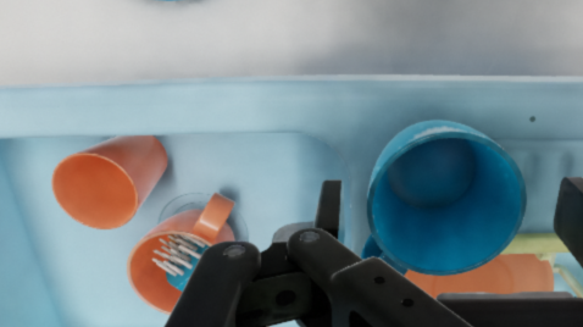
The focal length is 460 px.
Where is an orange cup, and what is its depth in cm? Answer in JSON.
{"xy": [110, 172], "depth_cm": 26.3}
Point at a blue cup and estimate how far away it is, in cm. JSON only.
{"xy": [461, 205], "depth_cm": 20.6}
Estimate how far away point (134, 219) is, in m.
0.289
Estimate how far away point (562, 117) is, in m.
0.200
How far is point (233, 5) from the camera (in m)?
0.272
